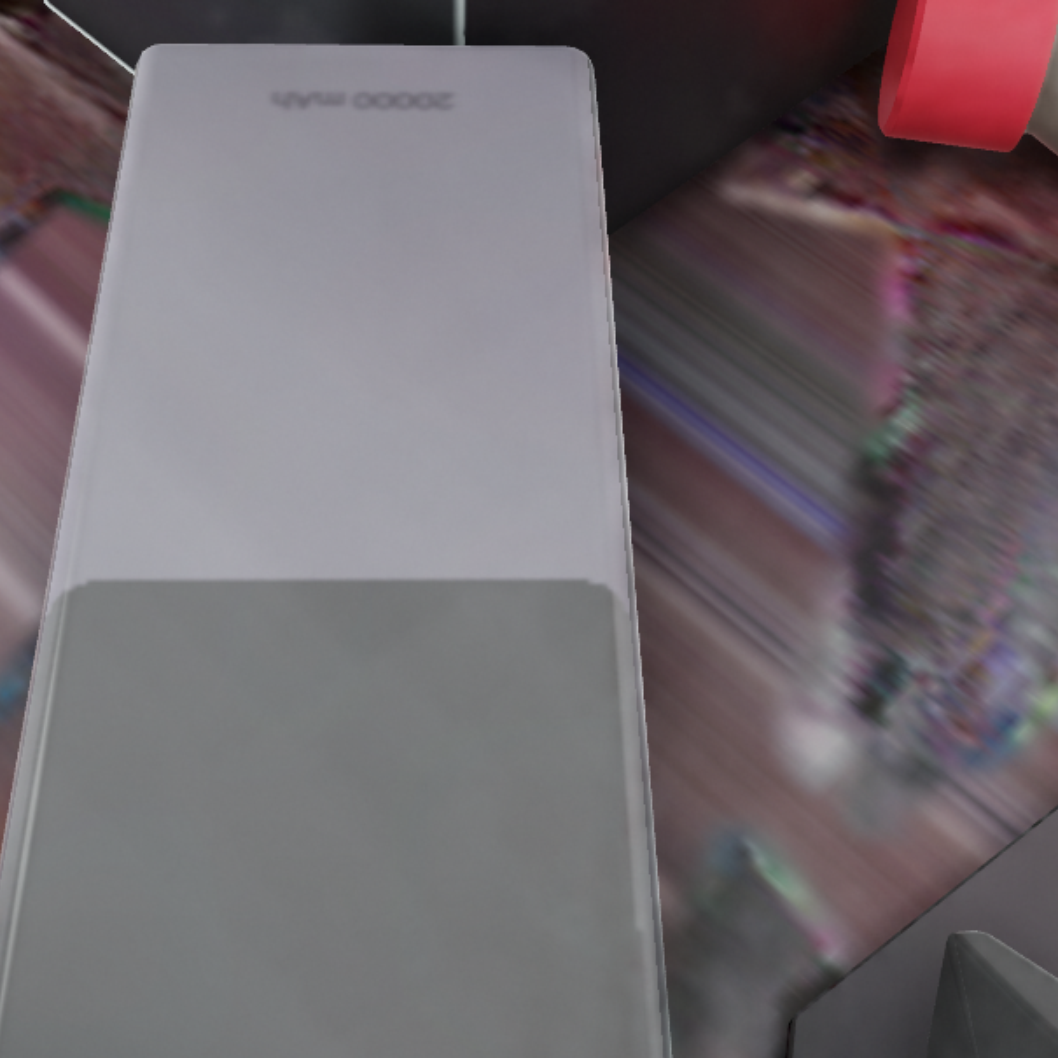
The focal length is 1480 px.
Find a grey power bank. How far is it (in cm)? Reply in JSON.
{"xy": [439, 1009], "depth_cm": 10.7}
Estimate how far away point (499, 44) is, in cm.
17.1
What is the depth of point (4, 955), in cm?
10.8
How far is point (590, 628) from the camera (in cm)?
12.4
